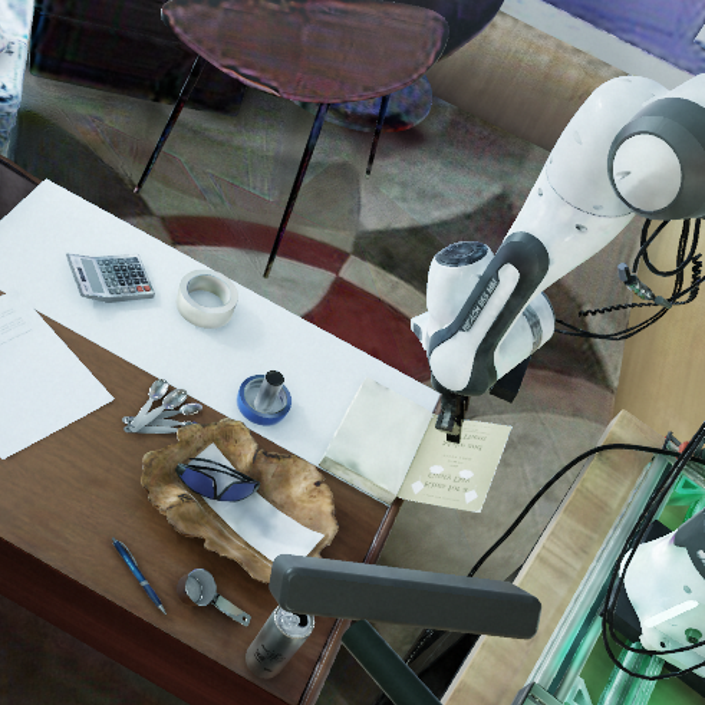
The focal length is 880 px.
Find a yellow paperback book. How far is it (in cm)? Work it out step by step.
Location: (391, 465)
Opposite edges: (339, 427), (492, 480)
Apparent size = sqrt((492 - 339)^2 + (480 - 427)^2) = 162 px
Physical size: about 26.8 cm
Depth = focal length * physical size / apparent size = 880 * 26.8 / 162 = 145.6 cm
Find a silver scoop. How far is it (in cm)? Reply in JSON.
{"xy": [188, 585], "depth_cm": 129.6}
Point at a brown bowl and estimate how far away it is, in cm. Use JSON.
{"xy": [190, 517], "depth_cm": 133.1}
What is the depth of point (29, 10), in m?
2.267
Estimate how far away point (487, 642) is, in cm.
102.9
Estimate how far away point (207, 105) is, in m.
2.583
